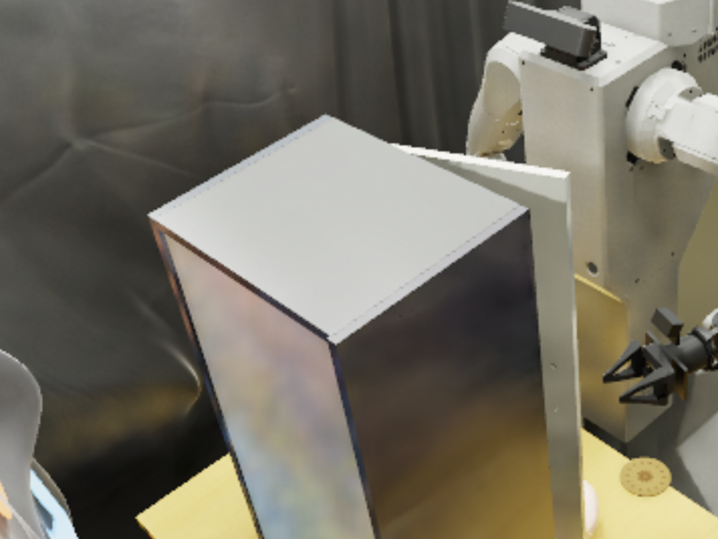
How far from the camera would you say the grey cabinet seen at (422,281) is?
4.1 ft
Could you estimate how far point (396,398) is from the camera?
4.3 ft
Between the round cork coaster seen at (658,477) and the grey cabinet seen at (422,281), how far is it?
3.6 ft
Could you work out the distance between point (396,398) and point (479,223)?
0.8 ft
